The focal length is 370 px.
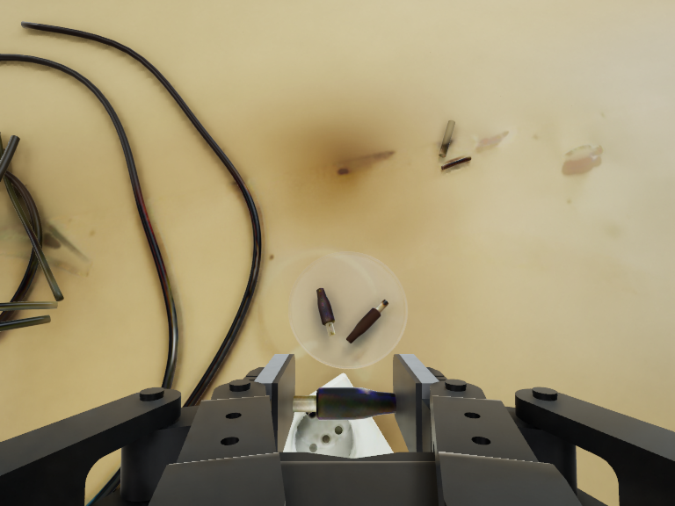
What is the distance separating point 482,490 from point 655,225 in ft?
1.31

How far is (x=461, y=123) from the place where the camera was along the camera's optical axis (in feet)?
1.21

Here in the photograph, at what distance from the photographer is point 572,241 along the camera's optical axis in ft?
1.05

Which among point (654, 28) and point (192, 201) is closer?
point (192, 201)

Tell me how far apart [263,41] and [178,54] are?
0.302ft

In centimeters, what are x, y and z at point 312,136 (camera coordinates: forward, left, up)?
(36.0, 2.4, 11.4)

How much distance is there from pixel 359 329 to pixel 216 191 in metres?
0.18

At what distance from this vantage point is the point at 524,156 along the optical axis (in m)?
0.35

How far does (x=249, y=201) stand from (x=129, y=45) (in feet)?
0.82

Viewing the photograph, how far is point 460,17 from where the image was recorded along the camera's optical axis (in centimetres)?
42.9

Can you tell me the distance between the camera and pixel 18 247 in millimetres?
312

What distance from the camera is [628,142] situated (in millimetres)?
363

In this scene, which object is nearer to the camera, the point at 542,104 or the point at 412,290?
the point at 412,290

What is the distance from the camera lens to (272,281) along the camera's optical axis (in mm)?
303

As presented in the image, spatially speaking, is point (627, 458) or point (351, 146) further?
point (351, 146)

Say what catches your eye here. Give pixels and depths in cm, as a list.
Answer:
- black cable (171, 91): 37.0 cm
- barrel plug (331, 401): 12.4 cm

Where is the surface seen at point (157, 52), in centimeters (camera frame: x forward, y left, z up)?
(40.1, 19.5, 21.8)

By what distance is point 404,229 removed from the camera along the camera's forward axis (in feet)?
1.06
